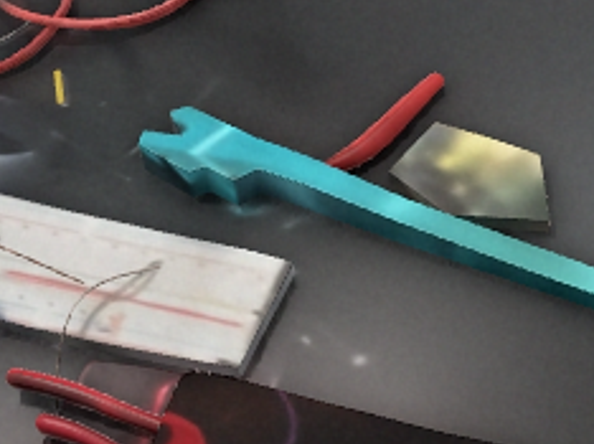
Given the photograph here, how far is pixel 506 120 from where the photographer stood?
72.3 centimetres

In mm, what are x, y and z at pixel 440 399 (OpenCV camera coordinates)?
(56, 70, 656)

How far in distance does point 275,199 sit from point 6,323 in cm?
12.1

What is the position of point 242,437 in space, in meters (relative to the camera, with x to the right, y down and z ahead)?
(-0.020, 0.081, 0.639)

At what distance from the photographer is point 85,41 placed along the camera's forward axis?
30.12 inches

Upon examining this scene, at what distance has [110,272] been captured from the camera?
2.261 feet

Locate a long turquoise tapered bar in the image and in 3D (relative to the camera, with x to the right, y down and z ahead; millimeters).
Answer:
(326,191), at (12, -13, 688)

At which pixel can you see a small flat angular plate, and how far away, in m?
[437, 176], 0.700 m

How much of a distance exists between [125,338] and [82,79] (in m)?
0.140

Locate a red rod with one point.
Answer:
(382, 130)

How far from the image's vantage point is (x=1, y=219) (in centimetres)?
70.8

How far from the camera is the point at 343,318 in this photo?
679mm

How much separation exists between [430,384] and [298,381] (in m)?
0.052

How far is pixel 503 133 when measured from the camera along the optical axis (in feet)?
2.361

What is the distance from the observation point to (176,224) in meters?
0.709

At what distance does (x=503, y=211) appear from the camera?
2.256ft

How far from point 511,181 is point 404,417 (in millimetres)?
112
